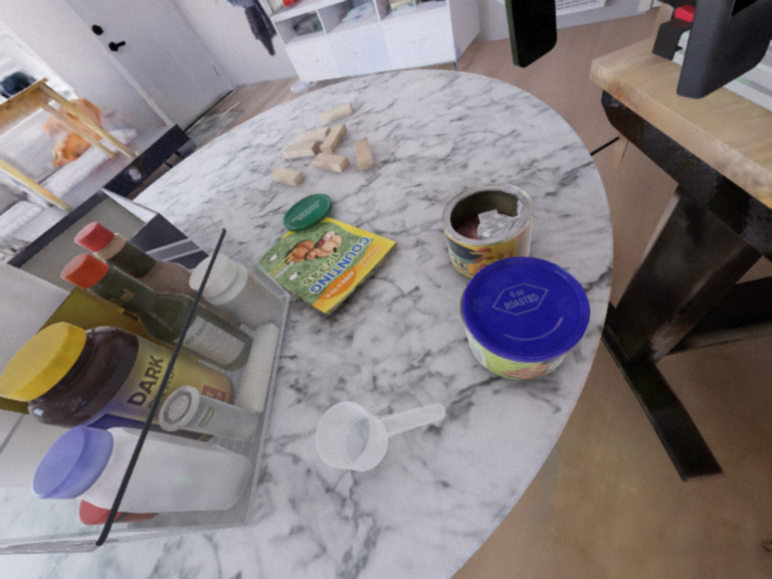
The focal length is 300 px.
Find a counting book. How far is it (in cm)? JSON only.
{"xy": [338, 251], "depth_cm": 40.8}
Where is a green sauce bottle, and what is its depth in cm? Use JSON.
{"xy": [173, 307], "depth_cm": 27.8}
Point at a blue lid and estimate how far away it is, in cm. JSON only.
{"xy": [534, 311], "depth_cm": 22.2}
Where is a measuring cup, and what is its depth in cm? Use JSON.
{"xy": [361, 450], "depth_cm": 26.6}
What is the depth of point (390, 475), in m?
0.249
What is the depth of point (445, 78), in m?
0.606
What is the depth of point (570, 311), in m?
0.214
